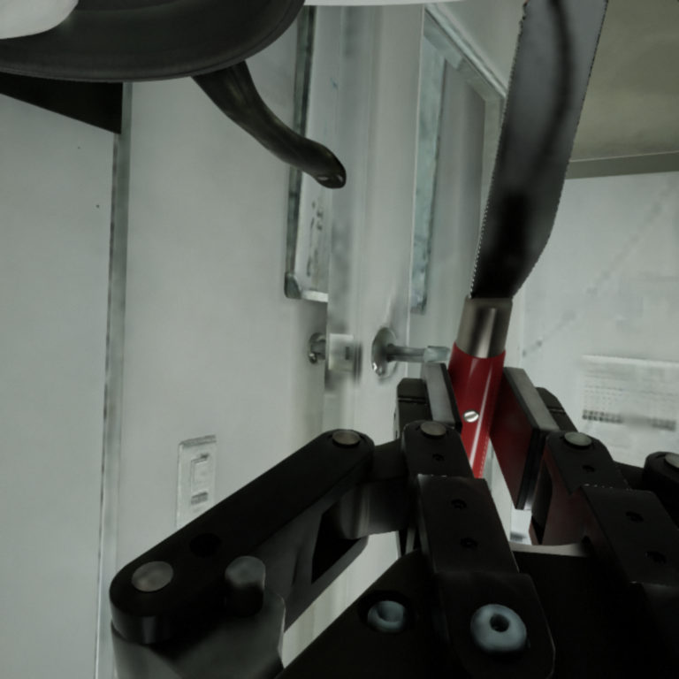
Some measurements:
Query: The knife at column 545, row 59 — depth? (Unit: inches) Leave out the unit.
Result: 4.8
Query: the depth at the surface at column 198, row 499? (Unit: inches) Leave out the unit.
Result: 33.5
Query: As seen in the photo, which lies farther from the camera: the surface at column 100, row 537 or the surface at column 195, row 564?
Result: surface at column 100, row 537
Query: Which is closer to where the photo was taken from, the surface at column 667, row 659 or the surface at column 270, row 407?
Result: surface at column 667, row 659
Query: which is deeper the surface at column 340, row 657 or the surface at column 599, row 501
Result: surface at column 599, row 501
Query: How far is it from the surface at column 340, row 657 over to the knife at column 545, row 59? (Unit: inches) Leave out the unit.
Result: 4.5
